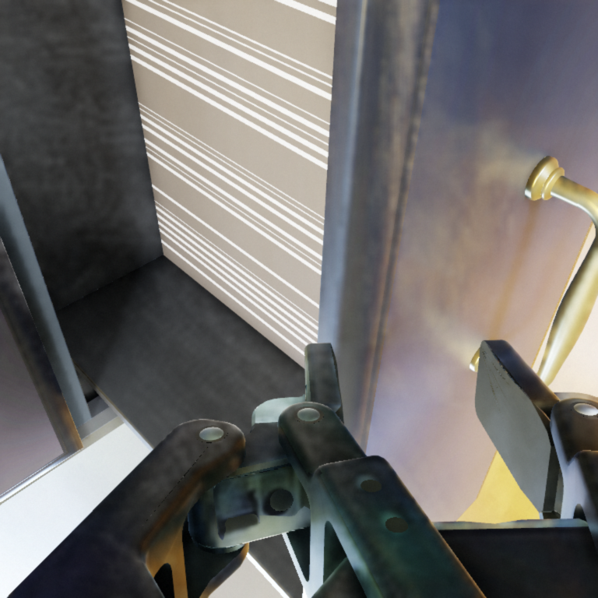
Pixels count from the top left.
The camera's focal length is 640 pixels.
What depth would a depth sensor at the camera report for the spot at (x=312, y=1), in meters? A rough figure will do. Format: JSON -> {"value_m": 0.36}
Depth comparison between the spot at (x=592, y=126) and the spot at (x=158, y=152): which is farther? Format: JSON -> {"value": "spot at (x=158, y=152)"}
please estimate depth for the spot at (x=59, y=4)
I need it in meters. A rough figure will do. Format: JSON -> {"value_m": 0.47}
please estimate depth for the spot at (x=5, y=562)
I need it in meters. A rough figure will do. Format: JSON -> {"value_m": 1.36}
Please tell me the depth of the spot at (x=308, y=191) as seen from the camera. I need it in meters. A rough figure will do. Format: JSON -> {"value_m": 0.44}
From the camera, how far is the spot at (x=405, y=501), in meters? A rough figure will do. Format: JSON -> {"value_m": 0.09}
